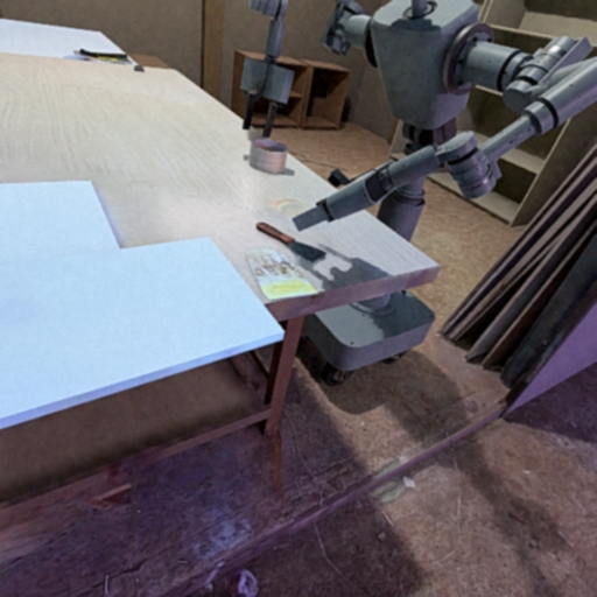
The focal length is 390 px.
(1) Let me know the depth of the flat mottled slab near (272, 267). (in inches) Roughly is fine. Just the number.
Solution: 30
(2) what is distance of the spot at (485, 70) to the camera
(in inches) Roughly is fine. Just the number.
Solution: 38
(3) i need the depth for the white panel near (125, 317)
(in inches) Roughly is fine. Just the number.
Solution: 21
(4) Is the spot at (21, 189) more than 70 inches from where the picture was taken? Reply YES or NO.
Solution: NO
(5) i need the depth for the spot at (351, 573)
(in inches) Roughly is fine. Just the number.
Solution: 51
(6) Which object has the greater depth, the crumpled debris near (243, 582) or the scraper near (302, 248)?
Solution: crumpled debris
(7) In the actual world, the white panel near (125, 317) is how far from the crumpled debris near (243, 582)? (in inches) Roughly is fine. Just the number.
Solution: 43
